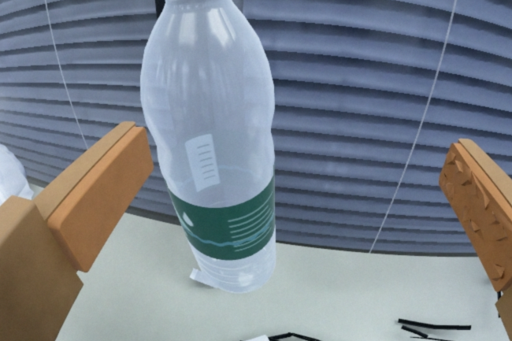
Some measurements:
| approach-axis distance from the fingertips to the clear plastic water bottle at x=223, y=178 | 45 mm |
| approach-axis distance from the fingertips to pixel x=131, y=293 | 51 mm |
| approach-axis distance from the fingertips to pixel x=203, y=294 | 63 mm |
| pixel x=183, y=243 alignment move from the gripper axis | left: 103 mm, down: 160 mm |
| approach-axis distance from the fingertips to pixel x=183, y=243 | 108 mm |
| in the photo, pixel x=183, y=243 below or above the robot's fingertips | below |
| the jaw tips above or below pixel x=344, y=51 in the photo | below |
